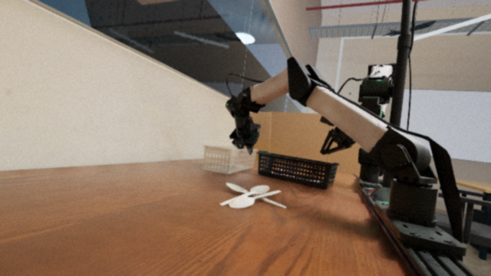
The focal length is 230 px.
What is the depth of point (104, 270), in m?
0.203
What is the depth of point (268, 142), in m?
1.574
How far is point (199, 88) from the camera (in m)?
1.115
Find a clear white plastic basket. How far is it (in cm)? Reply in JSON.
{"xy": [230, 161], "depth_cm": 79.5}
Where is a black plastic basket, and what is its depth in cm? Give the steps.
Position in the image: (308, 162)
Endpoints: (294, 183), (298, 158)
Size in pixels = sqrt((298 - 294)^2 + (183 - 158)^2) = 25 px
Physical size: about 9.2 cm
Depth = focal length * physical size / size in pixels = 230 * 9.2 / 25 = 84.6 cm
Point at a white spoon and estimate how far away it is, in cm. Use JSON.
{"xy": [232, 204], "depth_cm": 43.6}
